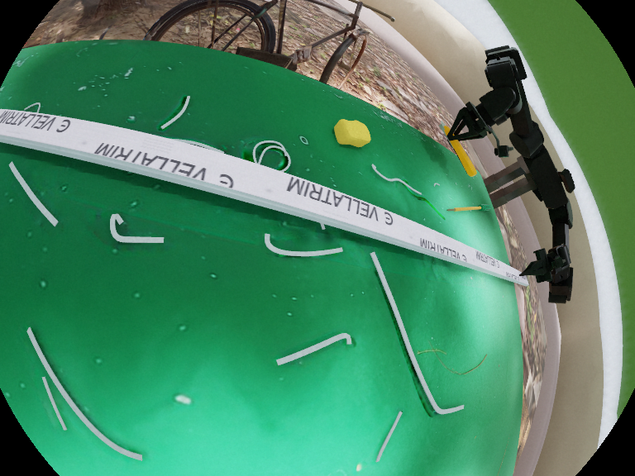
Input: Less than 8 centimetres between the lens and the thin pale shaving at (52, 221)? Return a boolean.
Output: False
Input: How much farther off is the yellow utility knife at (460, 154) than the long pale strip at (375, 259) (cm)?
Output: 17.4 centimetres
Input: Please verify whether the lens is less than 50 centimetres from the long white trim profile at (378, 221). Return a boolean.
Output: True
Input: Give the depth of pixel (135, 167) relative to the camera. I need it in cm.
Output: 16.2 centimetres
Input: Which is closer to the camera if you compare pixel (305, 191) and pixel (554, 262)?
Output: Pixel (305, 191)
